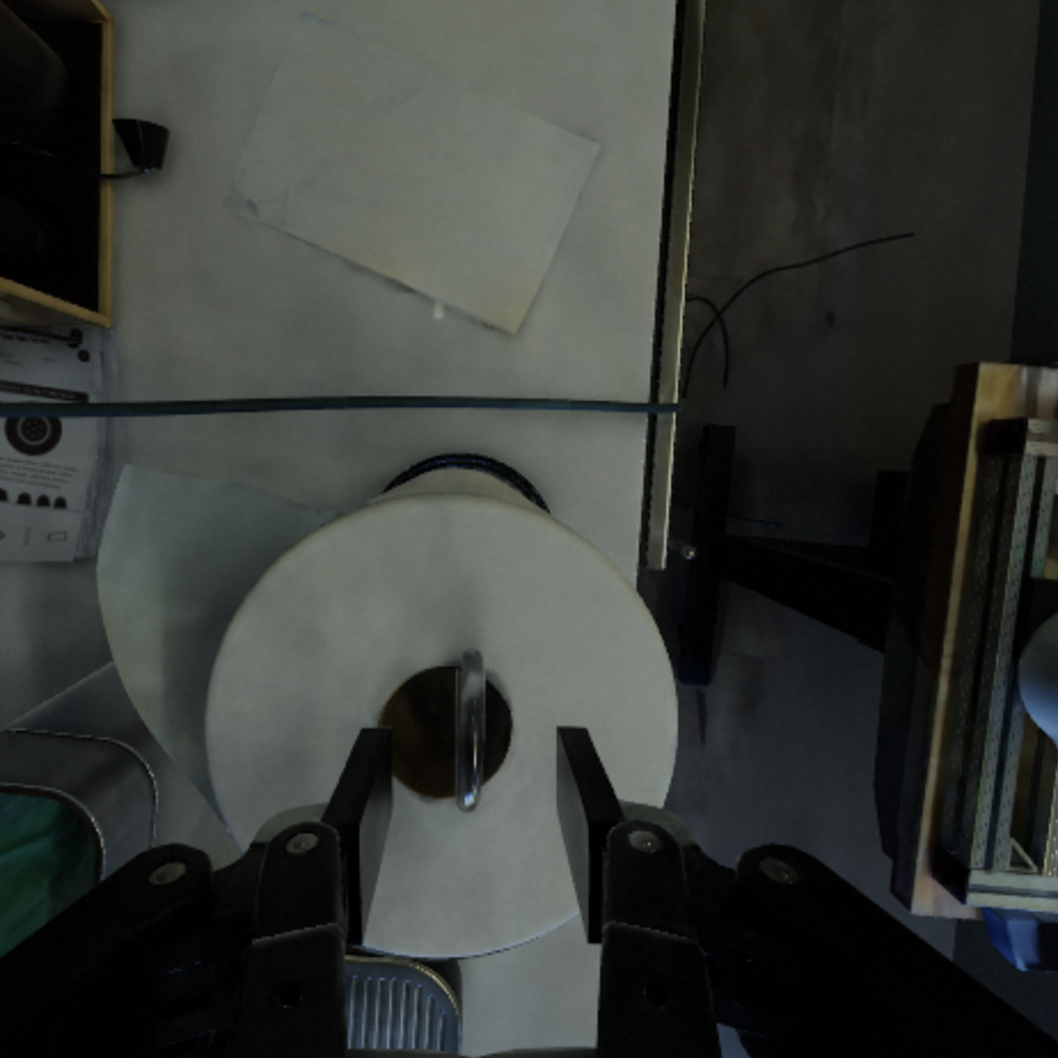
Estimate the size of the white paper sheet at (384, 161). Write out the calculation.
True span ≈ 27.6 cm
Endpoints: (262, 107), (560, 240)
Span in pixels = √((560 − 262)² + (240 − 107)²) = 326 px
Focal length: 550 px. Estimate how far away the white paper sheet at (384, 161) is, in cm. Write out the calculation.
Distance from the camera = focal length × true span ÷ span in pixels = 550 × 27.6 ÷ 326 = 46.6 cm
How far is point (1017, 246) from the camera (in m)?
1.358
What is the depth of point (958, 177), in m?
1.347
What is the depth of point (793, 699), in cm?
139.6
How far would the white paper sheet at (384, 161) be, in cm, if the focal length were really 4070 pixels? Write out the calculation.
Distance from the camera = focal length × true span ÷ span in pixels = 4070 × 27.6 ÷ 326 = 344.6 cm
